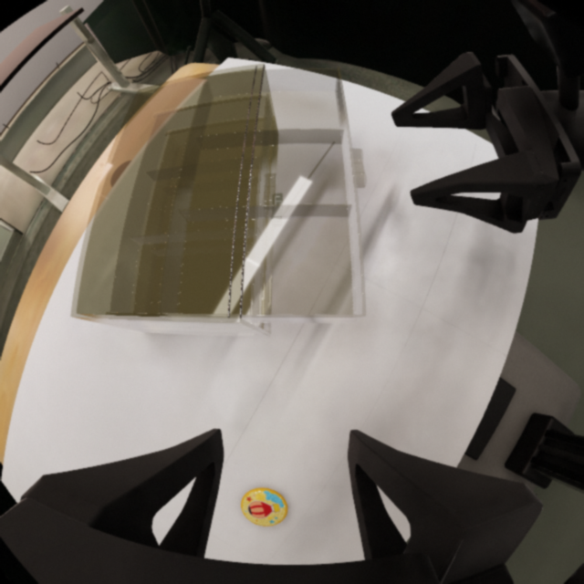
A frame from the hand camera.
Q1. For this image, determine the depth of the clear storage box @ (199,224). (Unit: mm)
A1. Approx. 174 mm

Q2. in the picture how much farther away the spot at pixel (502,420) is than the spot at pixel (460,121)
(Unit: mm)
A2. Approx. 366 mm

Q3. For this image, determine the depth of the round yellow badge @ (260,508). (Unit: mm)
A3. Approx. 216 mm

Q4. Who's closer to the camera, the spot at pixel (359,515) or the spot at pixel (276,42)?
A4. The spot at pixel (359,515)

